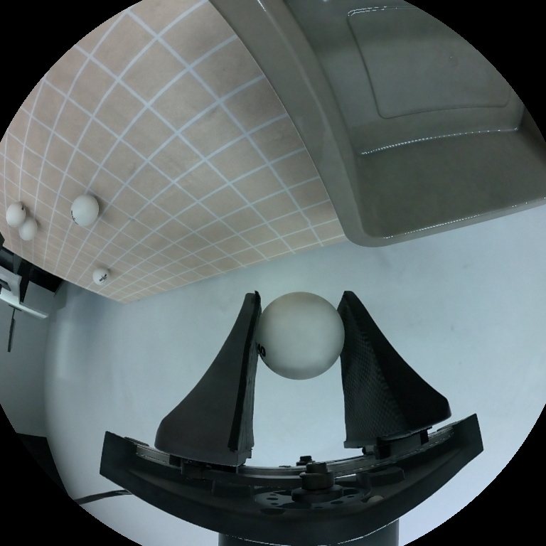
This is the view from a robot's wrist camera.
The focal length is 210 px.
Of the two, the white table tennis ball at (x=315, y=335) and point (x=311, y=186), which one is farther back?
Point (x=311, y=186), by depth.
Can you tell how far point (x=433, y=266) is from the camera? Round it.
23 centimeters.
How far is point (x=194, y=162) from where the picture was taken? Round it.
Estimated at 17 centimeters.
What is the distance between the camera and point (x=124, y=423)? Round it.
The depth is 39 centimeters.
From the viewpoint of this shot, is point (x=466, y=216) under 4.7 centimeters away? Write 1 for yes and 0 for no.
0
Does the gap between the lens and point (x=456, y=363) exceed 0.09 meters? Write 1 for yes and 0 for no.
1
